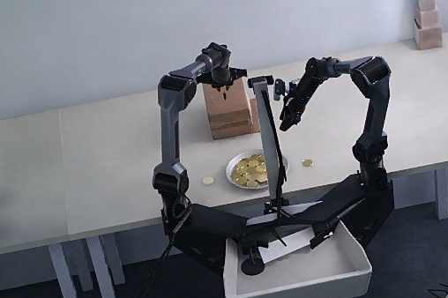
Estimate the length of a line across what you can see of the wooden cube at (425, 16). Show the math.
Real size ≈ 7.9 cm
Edges: (416, 17), (439, 15)
Size in pixels = √((439 - 416)² + (17 - 15)²) = 23 px
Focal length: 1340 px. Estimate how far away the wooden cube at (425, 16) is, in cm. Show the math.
Depth = focal length × real size / size in pixels = 1340 × 7.9 / 23 = 460.3 cm
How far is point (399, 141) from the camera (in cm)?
425.2
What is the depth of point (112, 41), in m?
4.487
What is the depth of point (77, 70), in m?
4.532
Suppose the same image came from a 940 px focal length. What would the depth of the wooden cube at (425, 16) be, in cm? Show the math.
Depth = focal length × real size / size in pixels = 940 × 7.9 / 23 = 322.9 cm
